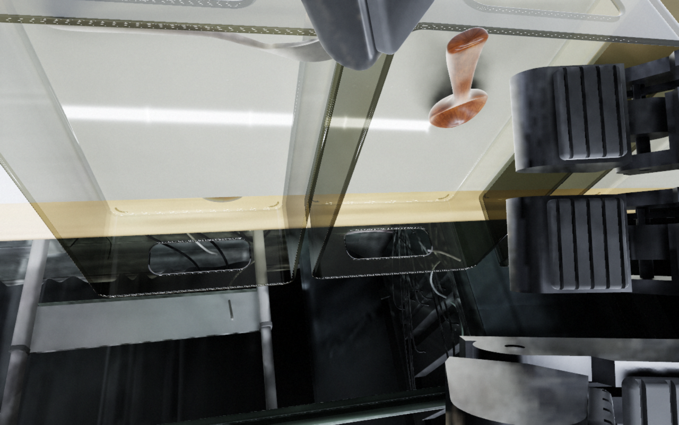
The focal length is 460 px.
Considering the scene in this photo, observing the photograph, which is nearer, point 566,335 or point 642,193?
point 642,193

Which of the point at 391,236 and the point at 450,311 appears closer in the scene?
the point at 450,311

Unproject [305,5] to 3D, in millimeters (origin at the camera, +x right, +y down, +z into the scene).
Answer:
(-6, -38, 85)

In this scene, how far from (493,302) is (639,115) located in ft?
4.345

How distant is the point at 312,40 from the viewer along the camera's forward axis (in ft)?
0.551

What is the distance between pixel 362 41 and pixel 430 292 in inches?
61.23

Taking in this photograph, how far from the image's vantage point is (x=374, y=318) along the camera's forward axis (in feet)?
6.144

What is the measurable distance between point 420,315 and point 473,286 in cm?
34.1

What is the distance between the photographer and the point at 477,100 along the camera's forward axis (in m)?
0.329

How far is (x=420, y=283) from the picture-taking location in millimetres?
1687

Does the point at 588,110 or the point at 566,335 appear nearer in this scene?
the point at 588,110

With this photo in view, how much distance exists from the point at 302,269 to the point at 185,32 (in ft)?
4.617

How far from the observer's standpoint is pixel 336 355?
5.002ft

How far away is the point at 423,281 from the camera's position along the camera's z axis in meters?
1.669

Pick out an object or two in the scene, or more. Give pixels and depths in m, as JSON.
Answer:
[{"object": "brown wooden spoon", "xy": [462, 109], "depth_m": 0.344}]

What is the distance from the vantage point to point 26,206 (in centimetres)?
40.7

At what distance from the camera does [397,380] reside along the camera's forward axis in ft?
5.891

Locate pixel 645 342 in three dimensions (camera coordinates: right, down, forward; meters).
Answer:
(0.050, 0.021, 0.076)
